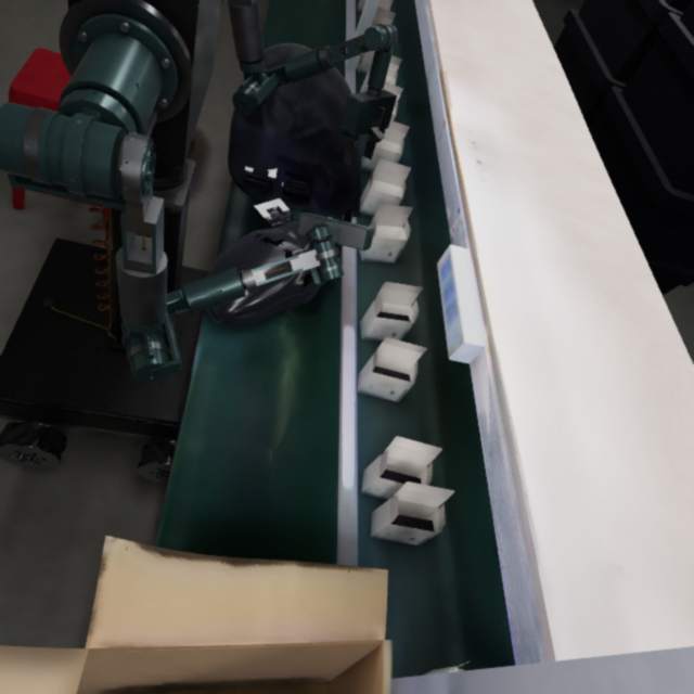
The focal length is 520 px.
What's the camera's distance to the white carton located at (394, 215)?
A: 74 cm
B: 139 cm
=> B
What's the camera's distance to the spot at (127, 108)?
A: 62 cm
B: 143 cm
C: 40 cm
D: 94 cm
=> A
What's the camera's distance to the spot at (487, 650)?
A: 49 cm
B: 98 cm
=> B
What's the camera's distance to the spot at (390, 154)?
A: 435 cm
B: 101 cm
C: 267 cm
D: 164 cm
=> D
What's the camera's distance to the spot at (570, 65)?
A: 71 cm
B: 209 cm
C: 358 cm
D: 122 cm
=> B
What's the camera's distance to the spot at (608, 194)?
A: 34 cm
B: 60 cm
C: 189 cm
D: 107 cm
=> D
